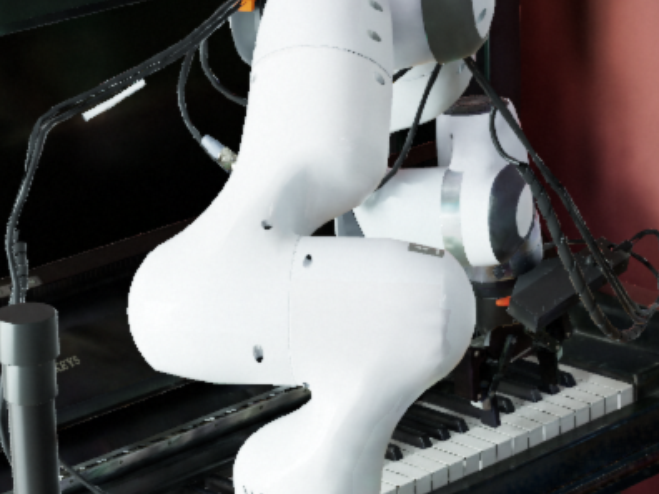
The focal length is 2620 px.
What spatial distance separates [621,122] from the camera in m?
3.092

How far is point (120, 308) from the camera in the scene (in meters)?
2.573

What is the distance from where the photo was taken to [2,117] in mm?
2515

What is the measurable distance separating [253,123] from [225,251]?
120mm

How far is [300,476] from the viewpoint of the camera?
1.916 metres

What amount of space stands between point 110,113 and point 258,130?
0.670 meters

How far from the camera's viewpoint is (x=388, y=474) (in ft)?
8.447

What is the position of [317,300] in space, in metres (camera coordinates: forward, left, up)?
(1.876, 0.009, -0.038)

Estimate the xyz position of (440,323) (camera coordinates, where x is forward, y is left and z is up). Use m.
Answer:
(1.873, -0.079, -0.055)

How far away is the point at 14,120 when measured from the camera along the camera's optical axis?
252.6cm

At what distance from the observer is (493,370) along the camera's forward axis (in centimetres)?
262.4

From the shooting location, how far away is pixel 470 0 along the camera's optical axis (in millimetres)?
2081

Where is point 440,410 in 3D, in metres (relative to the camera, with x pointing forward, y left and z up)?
(2.735, -0.116, -0.171)

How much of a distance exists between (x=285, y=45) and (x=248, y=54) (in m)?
0.155

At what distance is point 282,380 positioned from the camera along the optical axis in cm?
191.3
